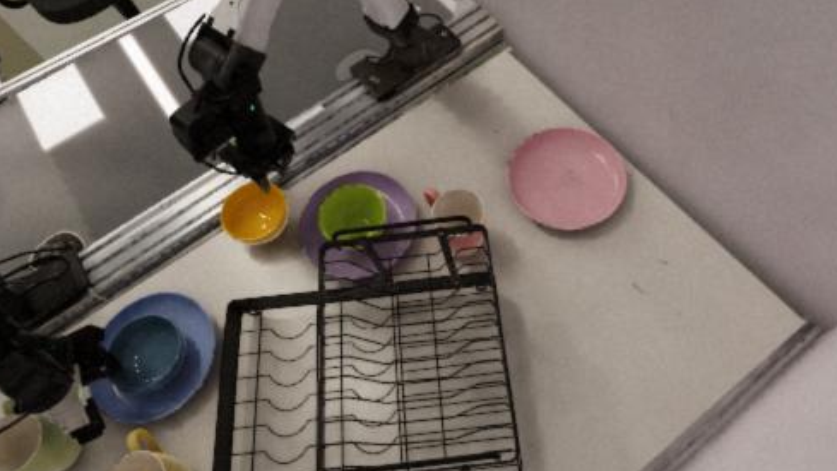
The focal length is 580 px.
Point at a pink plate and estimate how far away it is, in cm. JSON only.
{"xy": [586, 163], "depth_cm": 100.5}
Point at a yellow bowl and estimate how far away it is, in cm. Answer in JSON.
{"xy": [254, 206], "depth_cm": 100.9}
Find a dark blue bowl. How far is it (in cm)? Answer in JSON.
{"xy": [158, 339], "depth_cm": 91.2}
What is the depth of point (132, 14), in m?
2.080
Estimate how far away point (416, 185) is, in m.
1.017
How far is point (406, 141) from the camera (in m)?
1.064
